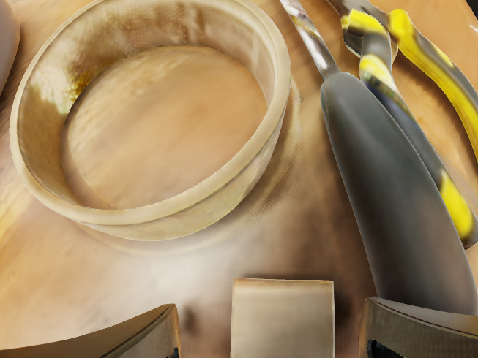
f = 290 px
Q1. Is the tool tip left of the brown tape roll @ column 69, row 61?
[A] Yes
[B] No
A1. B

Q2. How far laterally do the gripper fingers have to travel to be aligned with the yellow black pliers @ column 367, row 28?
[A] left: 0.041 metres
[B] right: 0.041 metres
A2. B

Q3. Am I, at my fingertips, closer than 0.031 metres to pixel column 424, row 140?
[A] No
[B] Yes
A3. A

Q4. Is the tool tip left of pixel column 468, row 115?
[A] Yes
[B] No
A4. A

